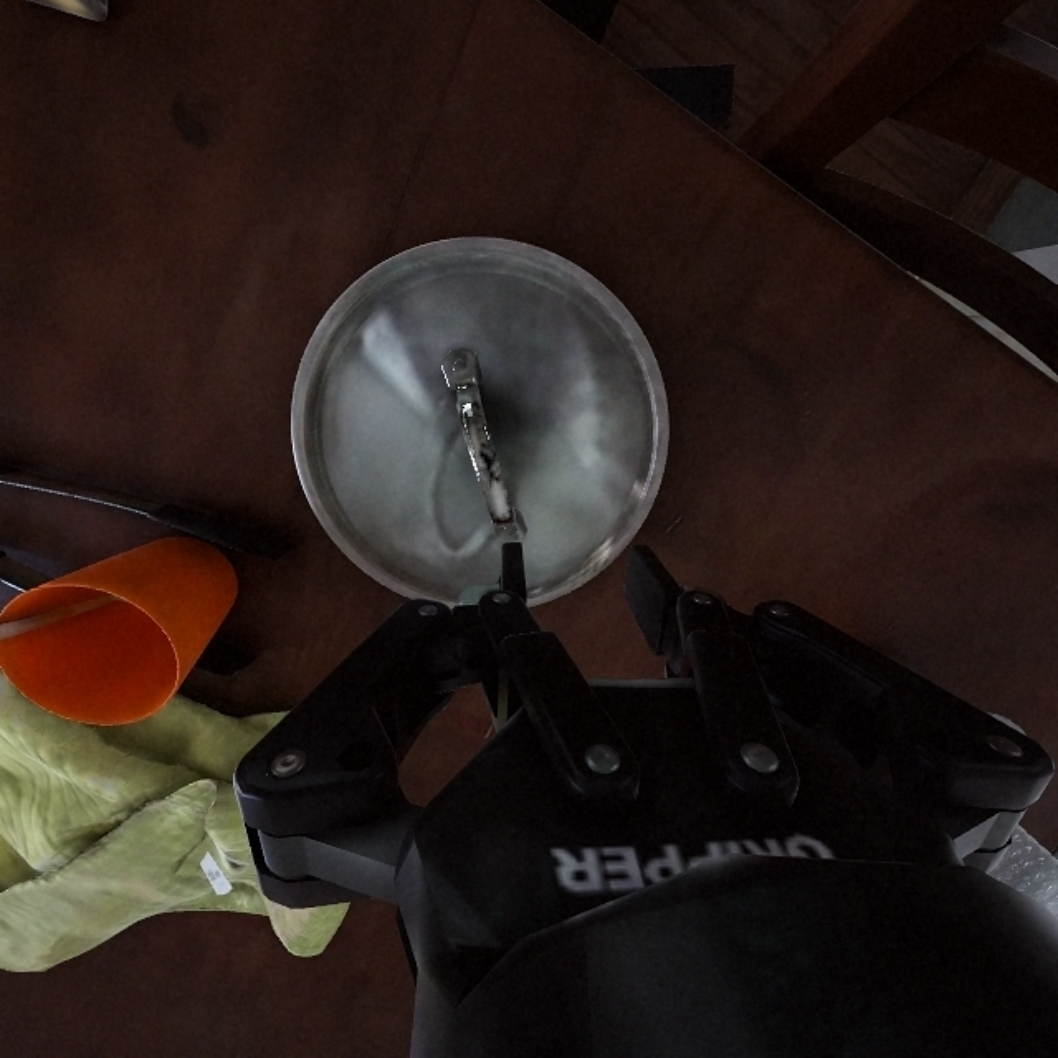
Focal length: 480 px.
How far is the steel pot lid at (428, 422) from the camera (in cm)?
24.1
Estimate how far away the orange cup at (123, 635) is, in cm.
23.1
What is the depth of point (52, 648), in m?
0.239
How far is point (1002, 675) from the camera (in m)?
0.390
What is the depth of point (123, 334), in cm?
25.1
